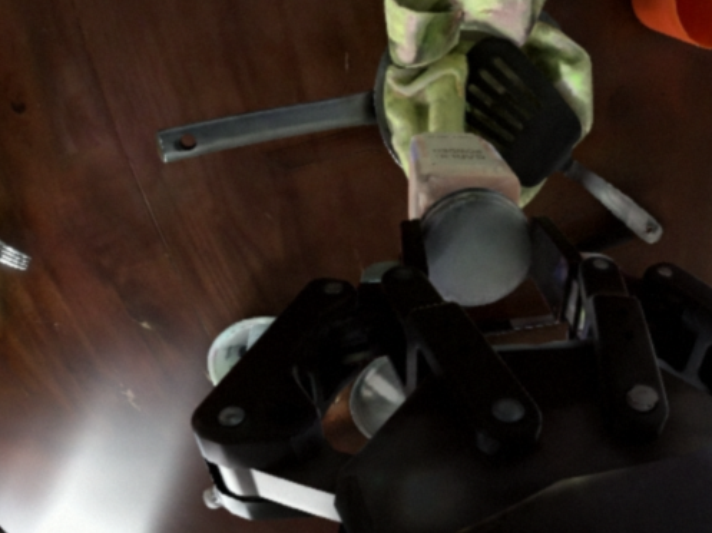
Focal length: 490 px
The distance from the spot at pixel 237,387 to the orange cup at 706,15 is 463 millimeters.
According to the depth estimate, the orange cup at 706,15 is 307 millimeters from the camera.
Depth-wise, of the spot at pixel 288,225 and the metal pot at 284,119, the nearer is the metal pot at 284,119.
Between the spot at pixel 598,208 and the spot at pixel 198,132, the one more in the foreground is the spot at pixel 198,132.
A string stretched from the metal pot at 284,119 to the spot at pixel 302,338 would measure 242 millimeters.
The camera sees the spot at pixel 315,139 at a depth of 411 millimeters.
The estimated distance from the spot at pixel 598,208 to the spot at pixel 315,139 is 286 millimeters.
